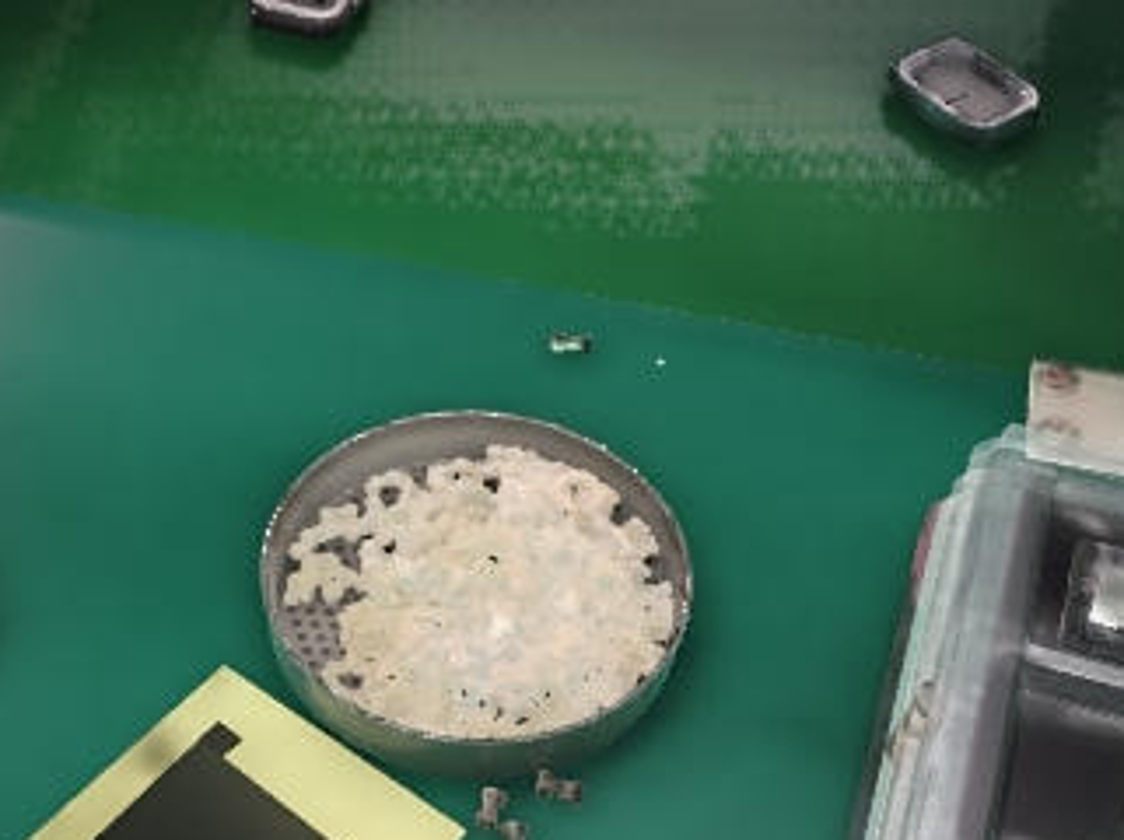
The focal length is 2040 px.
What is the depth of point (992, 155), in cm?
70.3
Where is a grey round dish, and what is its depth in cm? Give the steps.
Pixel: (306, 631)
Opposite edges: (263, 595), (692, 595)
Size in the image = 692 - 263 = 429 px
True size ~ 11.7 cm
Depth = focal length * true size / size in the image = 2040 * 11.7 / 429 = 55.6 cm
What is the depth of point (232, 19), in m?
0.737
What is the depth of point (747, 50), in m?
0.736
